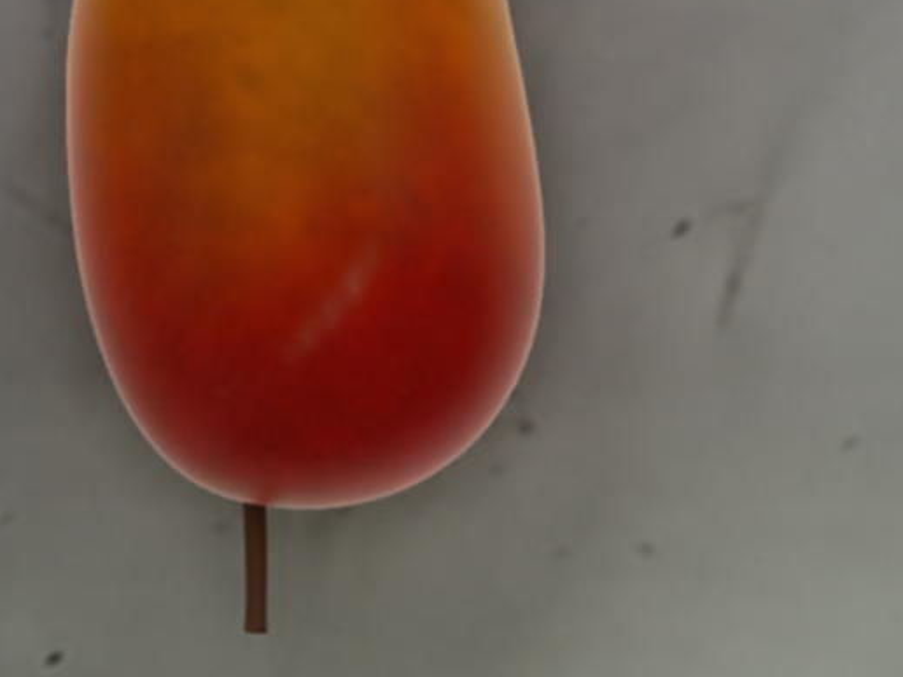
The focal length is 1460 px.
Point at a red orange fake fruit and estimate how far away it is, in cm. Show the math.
Pixel: (333, 315)
Edges: (73, 219), (533, 144)
Size in pixels = √((533 - 73)² + (219 - 144)²) = 466 px
Physical size ≈ 4.6 cm
Distance = focal length · physical size / size in pixels = 1460 · 4.6 / 466 = 14.4 cm
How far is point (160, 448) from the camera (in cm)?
14.6
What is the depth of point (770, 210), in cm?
17.8
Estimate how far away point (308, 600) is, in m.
0.173
